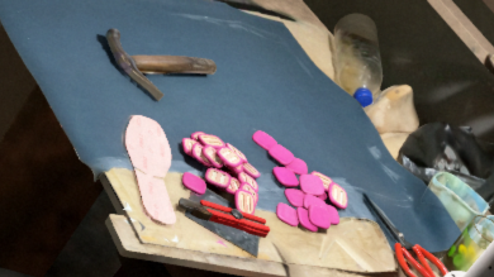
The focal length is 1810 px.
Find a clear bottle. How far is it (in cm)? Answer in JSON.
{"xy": [352, 63], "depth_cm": 316.3}
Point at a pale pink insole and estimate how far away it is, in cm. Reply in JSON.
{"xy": [142, 133], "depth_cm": 268.8}
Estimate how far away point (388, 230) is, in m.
2.811
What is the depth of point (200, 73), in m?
2.942
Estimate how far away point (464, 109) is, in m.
3.261
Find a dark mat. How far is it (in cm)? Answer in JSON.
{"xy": [229, 234], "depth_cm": 260.7}
